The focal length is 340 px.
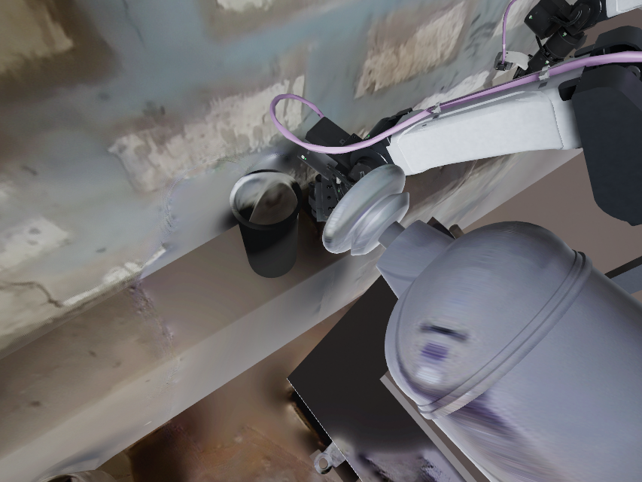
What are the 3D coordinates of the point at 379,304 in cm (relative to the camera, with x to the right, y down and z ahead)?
(7.7, 8.3, 43.3)

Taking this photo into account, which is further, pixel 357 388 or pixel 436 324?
pixel 357 388

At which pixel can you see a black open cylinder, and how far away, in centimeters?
(264, 242), 55.5 centimeters

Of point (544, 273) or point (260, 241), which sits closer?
point (544, 273)

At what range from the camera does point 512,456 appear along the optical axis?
0.654ft

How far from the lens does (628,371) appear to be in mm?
180

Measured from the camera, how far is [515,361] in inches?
7.46

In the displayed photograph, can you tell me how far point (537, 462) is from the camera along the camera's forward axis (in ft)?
0.625

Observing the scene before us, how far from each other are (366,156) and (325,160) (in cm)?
8.7

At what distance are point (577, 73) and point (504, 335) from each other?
20.3cm

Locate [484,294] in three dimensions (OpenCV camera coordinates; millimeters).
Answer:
(100, 32, 202)

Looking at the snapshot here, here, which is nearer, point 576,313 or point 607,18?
point 576,313

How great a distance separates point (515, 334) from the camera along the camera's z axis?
19.4 centimetres

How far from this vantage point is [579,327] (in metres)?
0.190

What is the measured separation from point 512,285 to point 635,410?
84 millimetres

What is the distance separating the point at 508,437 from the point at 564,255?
11.9 cm

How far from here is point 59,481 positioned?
79.4 centimetres

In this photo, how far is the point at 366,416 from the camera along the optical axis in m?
0.371
